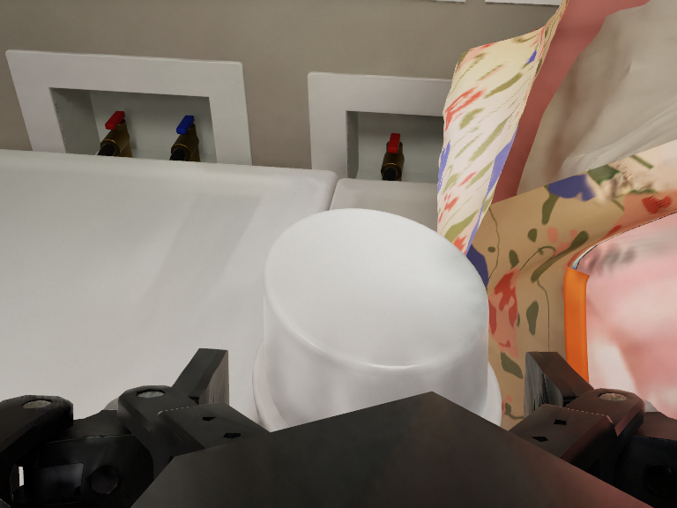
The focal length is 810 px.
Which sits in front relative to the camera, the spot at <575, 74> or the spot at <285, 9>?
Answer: The spot at <575, 74> is nearer the lens.
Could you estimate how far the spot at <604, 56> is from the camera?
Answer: Approximately 428 mm.
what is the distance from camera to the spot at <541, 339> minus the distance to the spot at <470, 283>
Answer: The spot at <541, 339> is farther by 115 mm.
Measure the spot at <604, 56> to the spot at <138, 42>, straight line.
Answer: Somewhere around 608 mm.
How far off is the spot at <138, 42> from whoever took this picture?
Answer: It's 899 mm away.
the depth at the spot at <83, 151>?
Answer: About 1043 mm.
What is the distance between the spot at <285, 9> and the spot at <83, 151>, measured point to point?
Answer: 355 mm
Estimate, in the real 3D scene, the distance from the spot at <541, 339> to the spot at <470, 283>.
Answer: Estimated: 125 mm.
